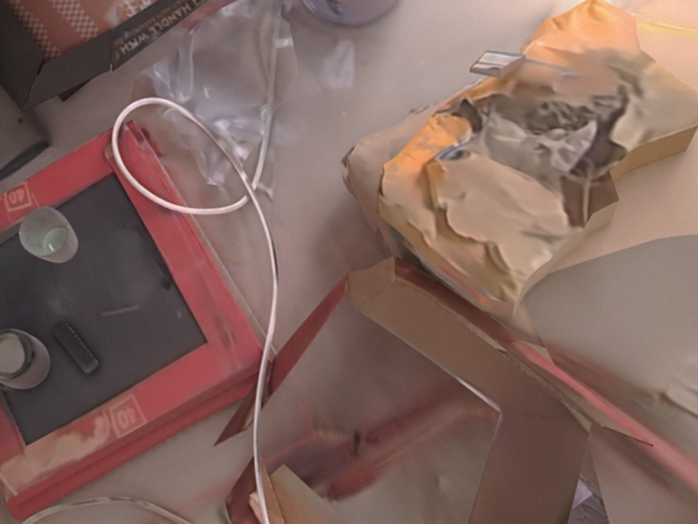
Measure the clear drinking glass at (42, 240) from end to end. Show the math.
True size ~ 6.8 cm
Opposite edges: (26, 251), (68, 223)
Size in the image = sqrt((68 - 26)**2 + (251 - 223)**2) = 50 px
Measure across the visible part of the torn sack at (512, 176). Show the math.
True size ~ 38.8 cm
Opposite edges: (422, 264), (643, 51)
Size in the image = sqrt((643 - 422)**2 + (264 - 51)**2) = 307 px
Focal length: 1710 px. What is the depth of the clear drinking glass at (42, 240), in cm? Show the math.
Depth = focal length * true size / size in the image = 1710 * 6.8 / 50 = 232.6 cm
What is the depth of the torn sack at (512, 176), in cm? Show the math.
Depth = focal length * true size / size in the image = 1710 * 38.8 / 307 = 216.1 cm
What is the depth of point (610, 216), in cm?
218.8
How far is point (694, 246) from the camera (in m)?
2.225
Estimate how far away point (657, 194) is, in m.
2.242
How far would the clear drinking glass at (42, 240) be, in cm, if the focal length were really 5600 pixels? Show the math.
Depth = focal length * true size / size in the image = 5600 * 6.8 / 50 = 761.6 cm
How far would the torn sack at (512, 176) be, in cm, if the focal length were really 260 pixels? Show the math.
Depth = focal length * true size / size in the image = 260 * 38.8 / 307 = 32.9 cm
